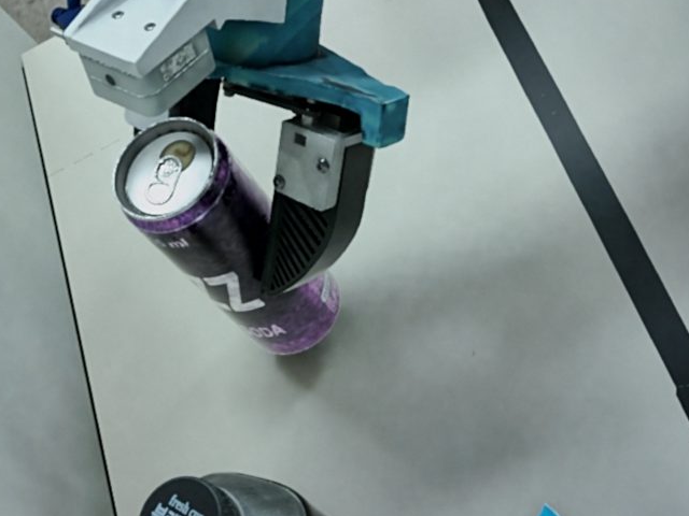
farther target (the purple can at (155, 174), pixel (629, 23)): pixel (629, 23)
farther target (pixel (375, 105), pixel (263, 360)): pixel (263, 360)
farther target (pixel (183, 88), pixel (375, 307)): pixel (375, 307)
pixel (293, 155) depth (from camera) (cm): 59
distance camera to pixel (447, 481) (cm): 66
